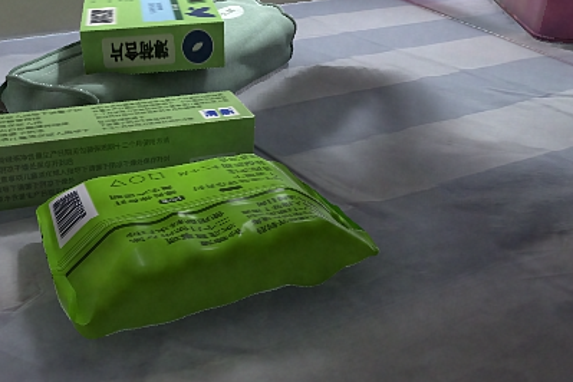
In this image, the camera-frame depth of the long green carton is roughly 300 mm.
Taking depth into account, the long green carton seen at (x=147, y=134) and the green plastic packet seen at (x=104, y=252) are 88 mm apart.
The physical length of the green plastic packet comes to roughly 111 mm.
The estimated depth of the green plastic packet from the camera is 228 mm.
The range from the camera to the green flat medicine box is 362 mm.
